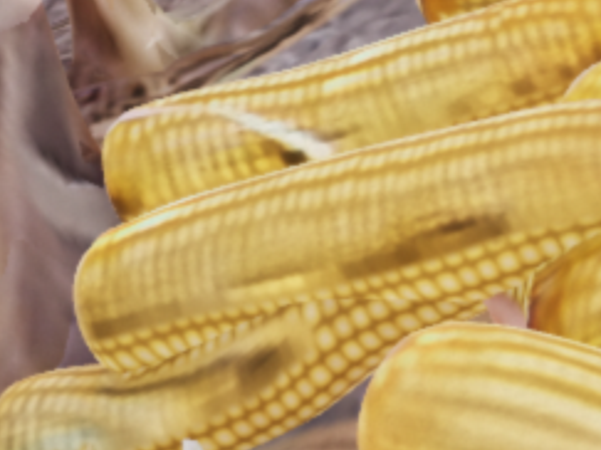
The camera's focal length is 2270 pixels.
Taking depth into account, pixel (77,134) and the bare yellow ear at pixel (446,208) are 24.0 cm apart.
Out of the bare yellow ear at pixel (446,208) and pixel (8,129), closest to the camera is the bare yellow ear at pixel (446,208).
Pixel (429,295) lies at a distance from pixel (560,176) of about 5.5 cm.
Along the camera's viewing axis, pixel (77,134) is 83.0 cm out.
Pixel (560,176) is at a depth of 60.9 cm.
The distance from the camera to pixel (567,270) is 60.7 cm.
In this photo, of pixel (429,295) and pixel (43,278), the one closer to the camera is pixel (429,295).
